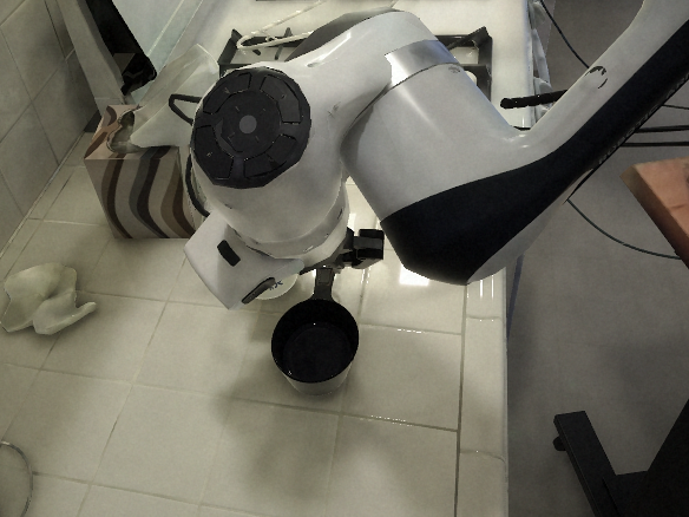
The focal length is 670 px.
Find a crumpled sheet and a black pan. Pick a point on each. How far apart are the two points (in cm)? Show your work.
Crumpled sheet: pixel (45, 298), depth: about 78.8 cm
Black pan: pixel (301, 339), depth: about 70.4 cm
Gap across the image: about 29.9 cm
Depth gap = 78.8 - 70.4 = 8.4 cm
Total distance = sqrt(gap across the image^2 + depth gap^2) = sqrt(29.9^2 + 8.4^2) = 31.1 cm
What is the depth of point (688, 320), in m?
1.744
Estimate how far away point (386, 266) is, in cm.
78.5
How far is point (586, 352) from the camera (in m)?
1.712
